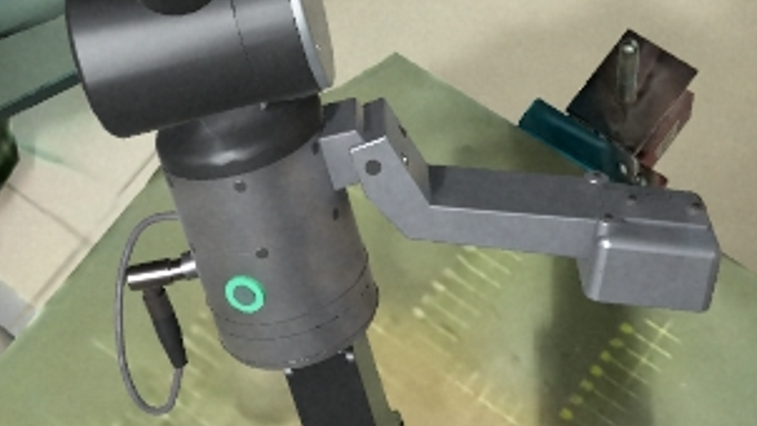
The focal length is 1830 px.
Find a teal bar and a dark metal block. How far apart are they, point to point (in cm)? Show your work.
Teal bar: at (610, 159), depth ≈ 105.3 cm
Dark metal block: at (625, 93), depth ≈ 105.9 cm
Offset in the image plane ≈ 3.9 cm
Depth offset = 105.9 - 105.3 = 0.6 cm
Straight-line distance = √(offset in the image plane² + depth offset²) = √(3.9² + 0.6²) = 3.9 cm
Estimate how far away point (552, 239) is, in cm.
60.8
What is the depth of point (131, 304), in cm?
104.2
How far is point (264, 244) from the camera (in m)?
0.594
